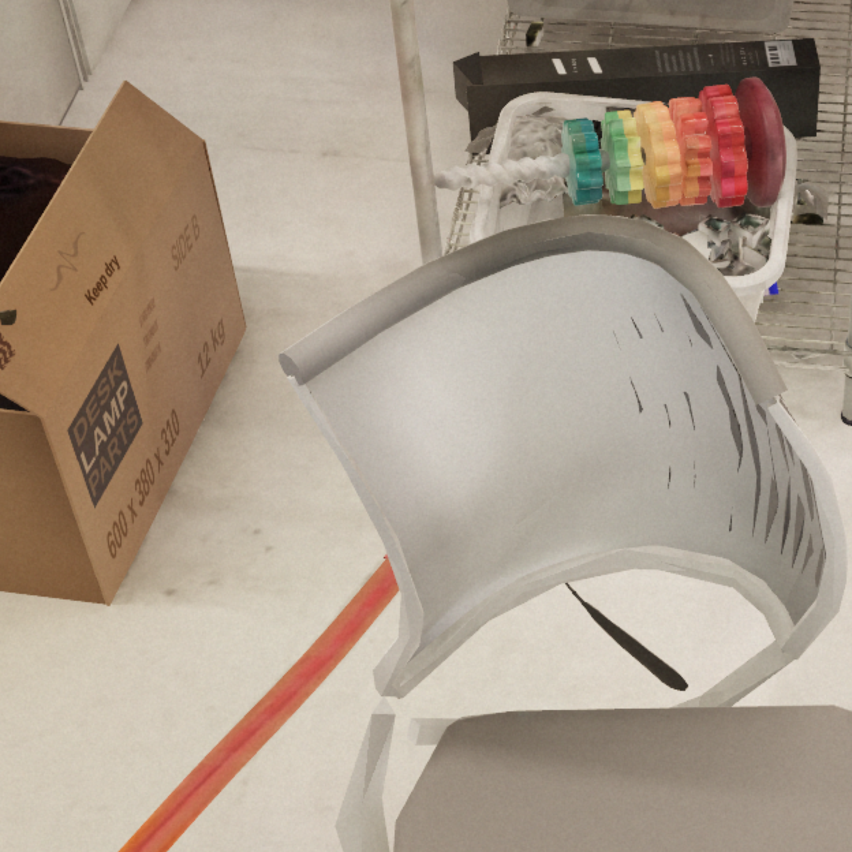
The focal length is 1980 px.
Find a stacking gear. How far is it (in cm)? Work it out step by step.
Position in the image: (664, 174)
Opposite edges: (652, 102), (667, 205)
Apparent span = √((667 - 652)² + (205 - 102)²) = 104 px
Actual span ≈ 12.2 cm
Depth = focal length × actual span / apparent span = 1980 × 12.2 / 104 = 232.3 cm
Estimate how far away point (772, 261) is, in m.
2.231
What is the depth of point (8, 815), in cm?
202.9
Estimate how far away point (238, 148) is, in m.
2.807
